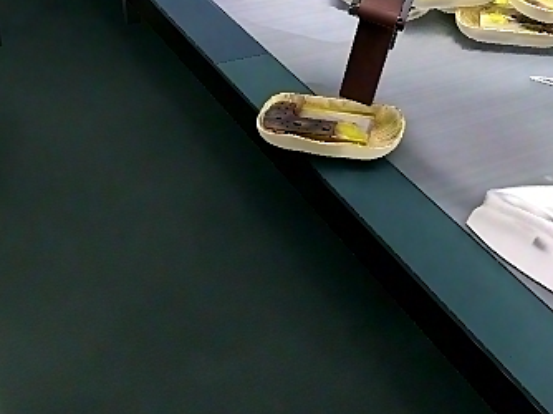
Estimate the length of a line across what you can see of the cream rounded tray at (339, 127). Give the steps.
True size ≈ 9.8 cm
Opposite edges: (256, 117), (402, 136)
Size in pixels = √((402 - 256)² + (136 - 117)²) = 147 px
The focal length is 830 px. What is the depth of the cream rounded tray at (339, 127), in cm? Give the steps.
Distance from the camera = focal length · true size / size in pixels = 830 · 9.8 / 147 = 55.3 cm
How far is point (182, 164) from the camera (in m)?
1.897
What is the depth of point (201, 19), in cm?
73.8
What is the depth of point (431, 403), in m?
1.345
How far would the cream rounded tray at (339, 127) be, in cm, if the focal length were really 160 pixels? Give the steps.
Distance from the camera = focal length · true size / size in pixels = 160 · 9.8 / 147 = 10.7 cm
